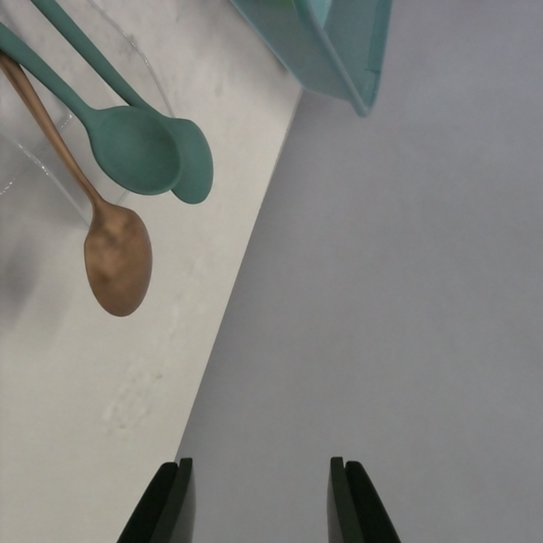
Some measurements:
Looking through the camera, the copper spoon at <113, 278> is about 20.7 centimetres away.
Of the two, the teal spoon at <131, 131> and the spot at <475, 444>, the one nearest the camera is the teal spoon at <131, 131>.
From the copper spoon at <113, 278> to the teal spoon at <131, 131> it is 7.1 centimetres.
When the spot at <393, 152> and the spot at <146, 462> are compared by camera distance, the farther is the spot at <393, 152>.
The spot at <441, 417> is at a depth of 42.7 centimetres.
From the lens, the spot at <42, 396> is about 27.8 centimetres away.
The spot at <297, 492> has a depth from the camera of 42.9 centimetres.
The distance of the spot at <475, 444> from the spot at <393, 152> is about 34.7 centimetres.
